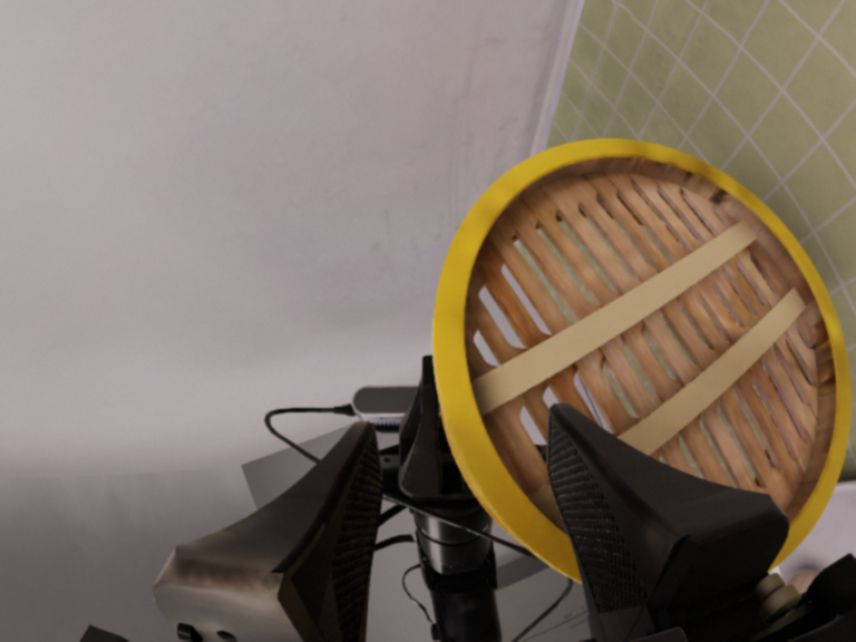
[request] Fingertips: closer than 12 in to the point at x=643, y=274?
[reply] Yep
[request] How far does the hand need to go straight ahead to be even with the bamboo steamer basket at x=804, y=363? No need to be exact.
[reply] 2 in
[request] how far is the point at x=606, y=103 in front of gripper along the direction its pointing
No need to be exact.
[reply] 11 in
[request] lateral delta fingertips to the bamboo steamer basket at x=804, y=363
No need to be exact.
[reply] Right 8 in
[request] Gripper vs the point at x=606, y=103 in the camera picture: move up or move down to point straight at it?
[reply] Up
